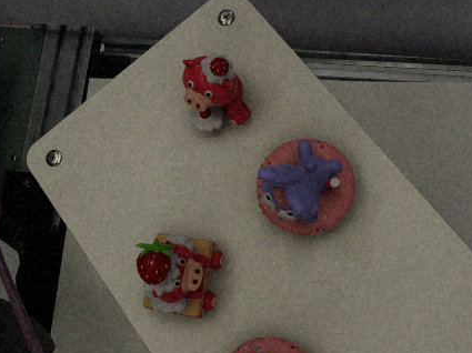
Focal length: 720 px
The real-world width of the purple rabbit toy at (303, 184) is close to 0.062 metres.
